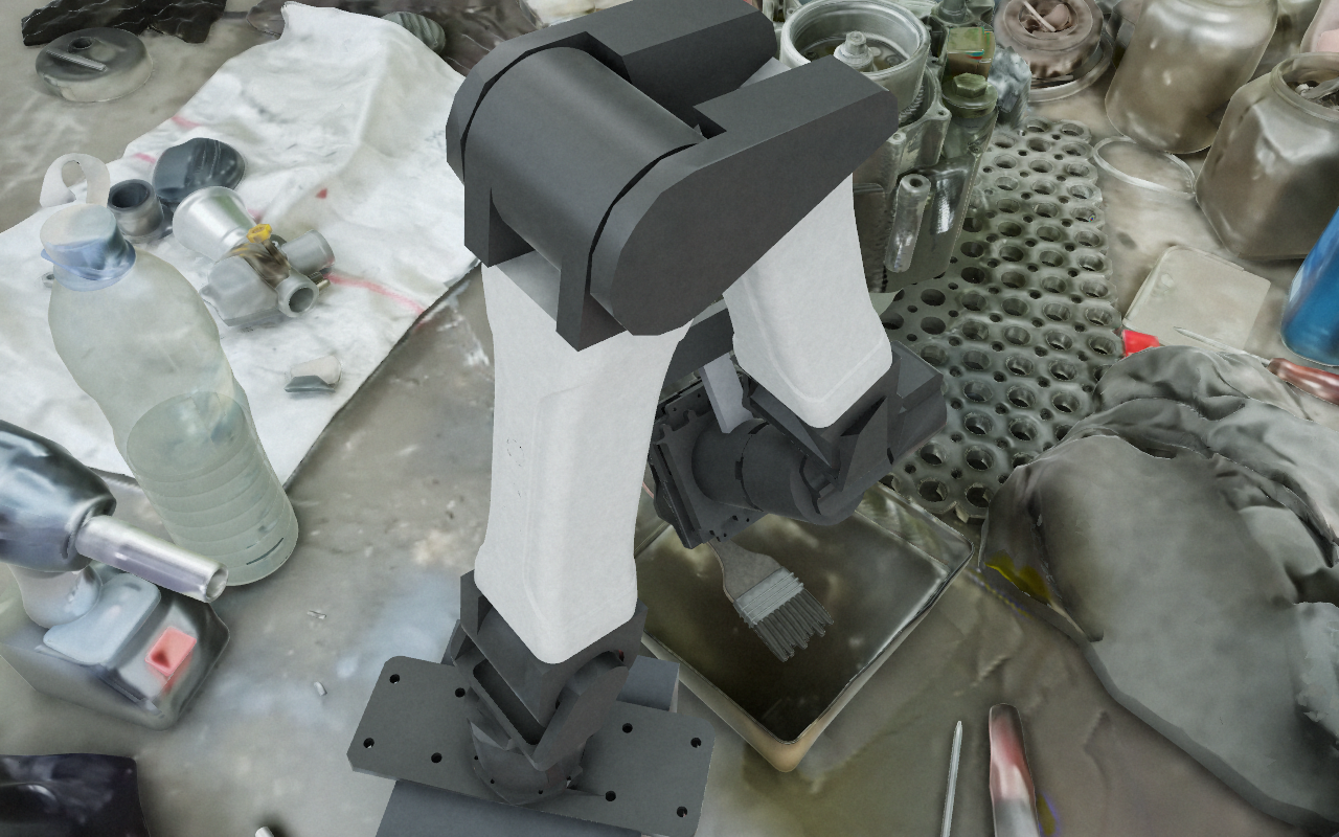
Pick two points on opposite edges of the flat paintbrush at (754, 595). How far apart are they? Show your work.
Real size ≈ 4.7 cm
Edges: (737, 611), (787, 569)
Size in pixels = sqrt((787 - 737)^2 + (611 - 569)^2) = 65 px
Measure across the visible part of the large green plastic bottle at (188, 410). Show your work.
Real size ≈ 8.6 cm
Edges: (119, 452), (237, 381)
Size in pixels = sqrt((237 - 119)^2 + (452 - 381)^2) = 138 px
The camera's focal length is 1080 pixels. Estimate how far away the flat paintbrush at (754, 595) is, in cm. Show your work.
Depth = focal length * real size / size in pixels = 1080 * 4.7 / 65 = 78.1 cm
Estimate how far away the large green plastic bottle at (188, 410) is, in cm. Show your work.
Depth = focal length * real size / size in pixels = 1080 * 8.6 / 138 = 67.3 cm
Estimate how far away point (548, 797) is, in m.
0.588
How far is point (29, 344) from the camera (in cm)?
96.1
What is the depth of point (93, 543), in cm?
57.9
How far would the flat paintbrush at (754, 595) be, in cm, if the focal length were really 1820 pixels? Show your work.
Depth = focal length * real size / size in pixels = 1820 * 4.7 / 65 = 131.6 cm
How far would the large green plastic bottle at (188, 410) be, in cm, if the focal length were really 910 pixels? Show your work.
Depth = focal length * real size / size in pixels = 910 * 8.6 / 138 = 56.7 cm
